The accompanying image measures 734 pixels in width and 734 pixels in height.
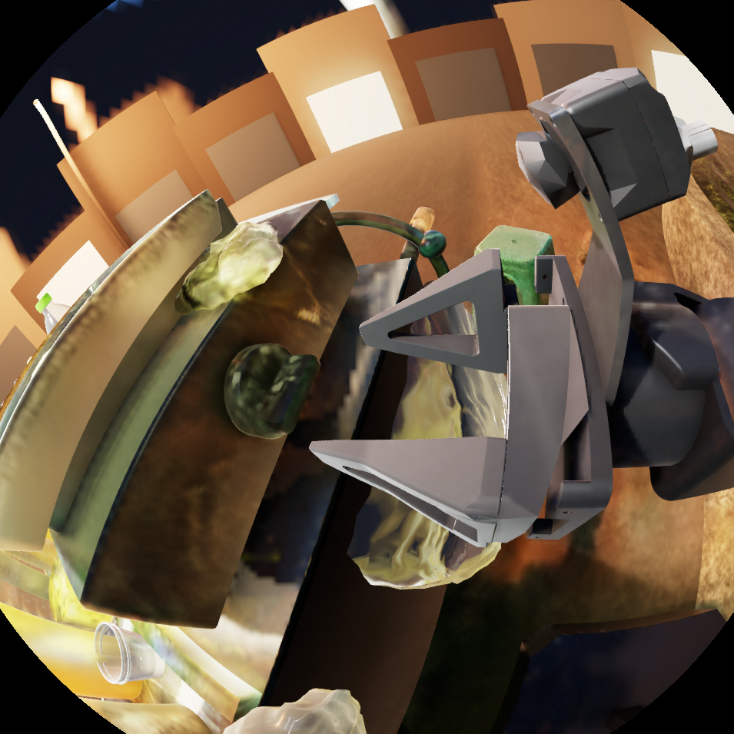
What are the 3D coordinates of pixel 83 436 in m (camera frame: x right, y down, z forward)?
(-0.150, 0.038, 0.109)

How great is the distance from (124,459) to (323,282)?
0.183 metres

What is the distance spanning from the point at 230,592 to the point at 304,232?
25.3 centimetres

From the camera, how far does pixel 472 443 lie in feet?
0.231

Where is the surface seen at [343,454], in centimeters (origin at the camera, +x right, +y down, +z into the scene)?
(-0.8, 3.0, 10.1)

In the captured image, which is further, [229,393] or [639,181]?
[229,393]

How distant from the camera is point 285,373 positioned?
6.23 inches

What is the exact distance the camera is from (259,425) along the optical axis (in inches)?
5.63

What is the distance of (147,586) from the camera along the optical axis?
0.281 feet

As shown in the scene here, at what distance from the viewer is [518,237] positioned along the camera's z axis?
107.1 centimetres

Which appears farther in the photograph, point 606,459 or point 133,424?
point 133,424

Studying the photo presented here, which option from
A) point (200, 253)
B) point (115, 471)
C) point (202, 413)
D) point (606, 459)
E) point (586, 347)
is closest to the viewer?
point (606, 459)

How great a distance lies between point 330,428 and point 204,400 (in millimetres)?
92

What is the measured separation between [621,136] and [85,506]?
21.4 cm

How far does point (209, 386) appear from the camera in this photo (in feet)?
0.443

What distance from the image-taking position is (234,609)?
13.4 cm

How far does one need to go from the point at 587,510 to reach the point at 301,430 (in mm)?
184

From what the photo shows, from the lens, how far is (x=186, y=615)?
9.9 centimetres

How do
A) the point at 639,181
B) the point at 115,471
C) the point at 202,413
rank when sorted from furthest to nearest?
the point at 202,413 → the point at 115,471 → the point at 639,181

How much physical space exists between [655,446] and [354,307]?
25.5 cm

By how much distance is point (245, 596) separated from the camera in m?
0.139

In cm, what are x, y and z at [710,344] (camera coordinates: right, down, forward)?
(10.7, -0.6, 5.1)
